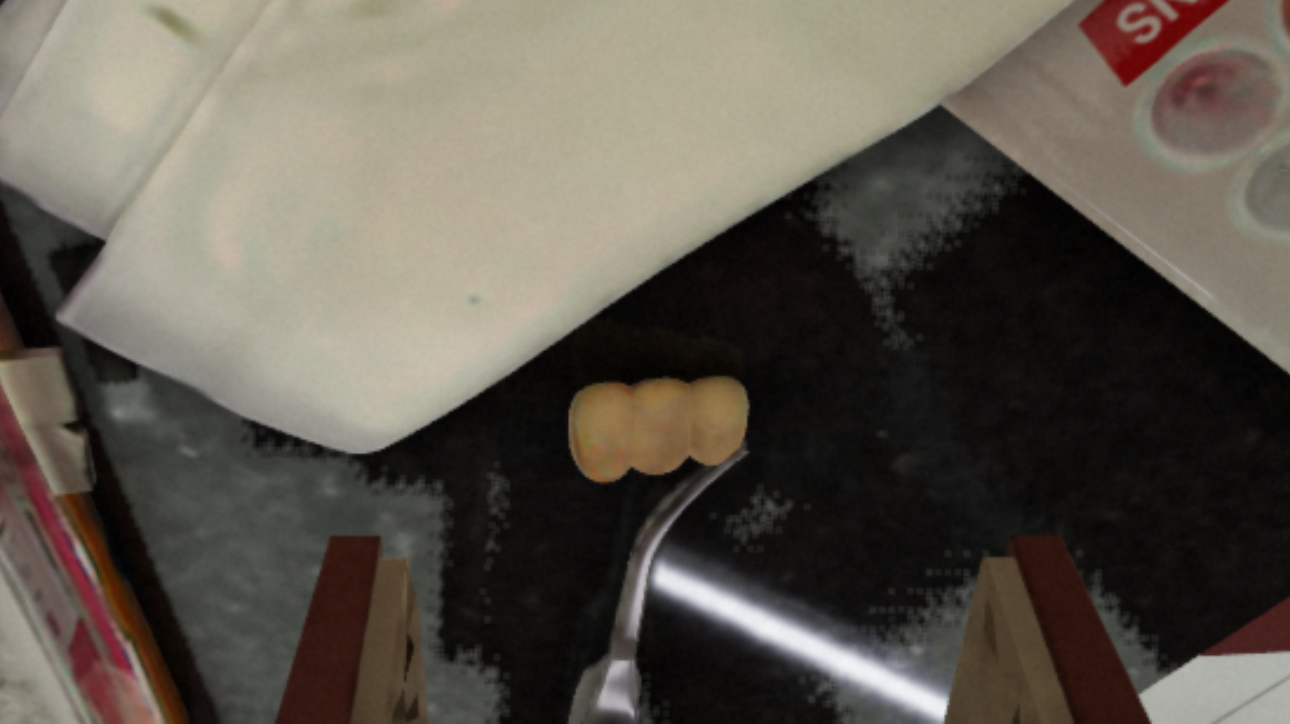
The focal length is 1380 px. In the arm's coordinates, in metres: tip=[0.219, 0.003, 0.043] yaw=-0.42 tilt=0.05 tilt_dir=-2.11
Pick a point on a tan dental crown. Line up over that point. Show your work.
Tan dental crown: pixel (654, 417)
Spot straight below the gripper: (661, 243)
Offset right in the picture ≈ -0.001 m
Offset up in the picture ≈ -0.018 m
Picture right, in the arm's axes = (cos(yaw), sin(yaw)) = (cos(-0.42), sin(-0.42)) = (0.913, -0.408)
Picture up, in the arm's axes = (-sin(yaw), cos(yaw)) = (0.408, 0.913)
Move = offset right × picture right + offset up × picture up = -0.001 × (0.913, -0.408) + (-0.018) × (0.408, 0.913) = (-0.008, -0.016) m
New position = tip + move = (0.219, 0.003) + (-0.008, -0.016) = (0.211, -0.013) m
Length of the move = √((-0.008)² + (-0.016)²) = 0.018 m
Lined up before the move (within 0.02 m)? 0.018 < 0.02, so yes
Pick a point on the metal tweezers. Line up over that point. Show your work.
Metal tweezers: pixel (619, 678)
Spot straight below the gripper: (661, 243)
Offset right in the picture ≈ -0.004 m
Offset up in the picture ≈ -0.063 m
Picture right, in the arm's axes = (cos(yaw), sin(yaw)) = (cos(-0.42), sin(-0.42)) = (0.913, -0.408)
Picture up, in the arm's axes = (-sin(yaw), cos(yaw)) = (0.408, 0.913)
Move = offset right × picture right + offset up × picture up = -0.004 × (0.913, -0.408) + (-0.063) × (0.408, 0.913) = (-0.029, -0.056) m
New position = tip + move = (0.219, 0.003) + (-0.029, -0.056) = (0.190, -0.053) m
Length of the move = √((-0.029)² + (-0.056)²) = 0.063 m
Lined up before the move (within 0.02 m)? 0.063 ≥ 0.02, so no
